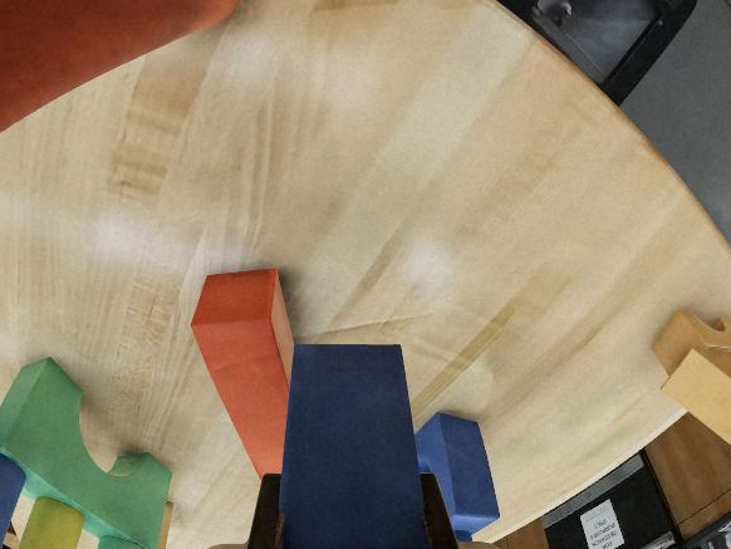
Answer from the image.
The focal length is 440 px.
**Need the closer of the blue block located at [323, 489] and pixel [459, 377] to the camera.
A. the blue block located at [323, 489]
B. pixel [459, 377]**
A.

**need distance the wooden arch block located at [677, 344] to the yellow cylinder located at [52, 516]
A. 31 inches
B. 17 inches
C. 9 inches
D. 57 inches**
B.

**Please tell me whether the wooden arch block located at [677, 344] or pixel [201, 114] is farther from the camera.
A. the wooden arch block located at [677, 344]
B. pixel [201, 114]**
A.

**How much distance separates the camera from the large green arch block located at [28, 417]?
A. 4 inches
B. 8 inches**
B.

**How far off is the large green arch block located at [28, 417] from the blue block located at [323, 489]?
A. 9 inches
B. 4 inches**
A.

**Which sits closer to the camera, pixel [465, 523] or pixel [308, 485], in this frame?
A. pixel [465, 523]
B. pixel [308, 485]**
B.

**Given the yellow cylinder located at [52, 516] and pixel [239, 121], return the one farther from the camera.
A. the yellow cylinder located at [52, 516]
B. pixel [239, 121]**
A.

